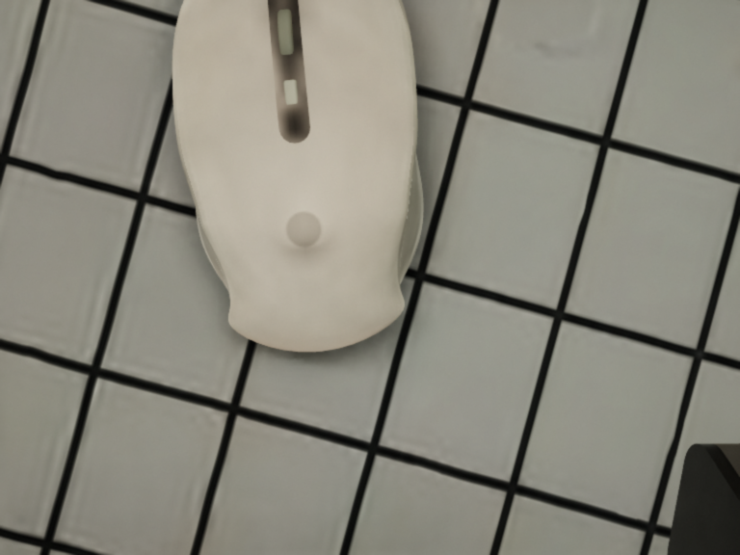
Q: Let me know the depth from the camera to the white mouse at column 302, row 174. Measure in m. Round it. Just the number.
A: 0.18
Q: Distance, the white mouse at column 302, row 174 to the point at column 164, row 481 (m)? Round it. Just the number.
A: 0.09
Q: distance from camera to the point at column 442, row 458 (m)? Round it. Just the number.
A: 0.21
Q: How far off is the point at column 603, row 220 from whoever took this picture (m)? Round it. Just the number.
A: 0.21
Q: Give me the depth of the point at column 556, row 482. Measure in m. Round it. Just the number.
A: 0.21
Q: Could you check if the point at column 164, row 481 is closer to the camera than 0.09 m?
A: No.
